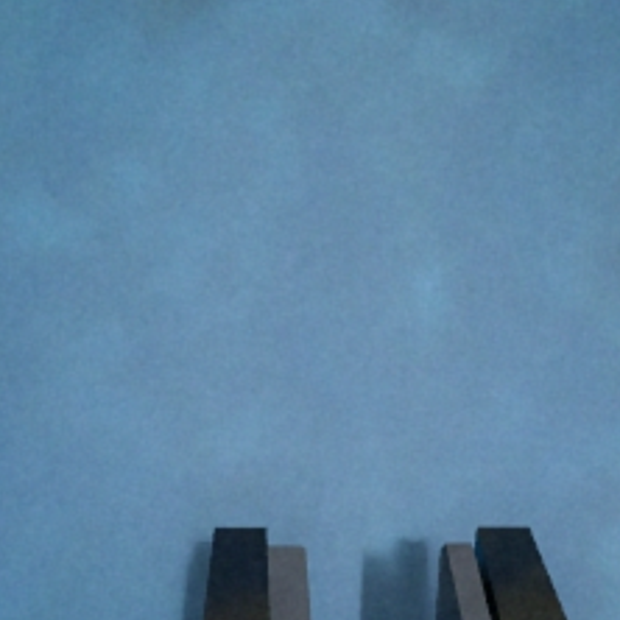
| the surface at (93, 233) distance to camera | 15.1 centimetres |
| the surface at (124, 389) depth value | 14.9 centimetres |
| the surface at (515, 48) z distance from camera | 15.5 centimetres |
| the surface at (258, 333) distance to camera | 15.0 centimetres |
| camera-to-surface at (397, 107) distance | 15.4 centimetres |
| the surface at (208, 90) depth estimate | 15.4 centimetres |
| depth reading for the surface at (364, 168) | 15.3 centimetres |
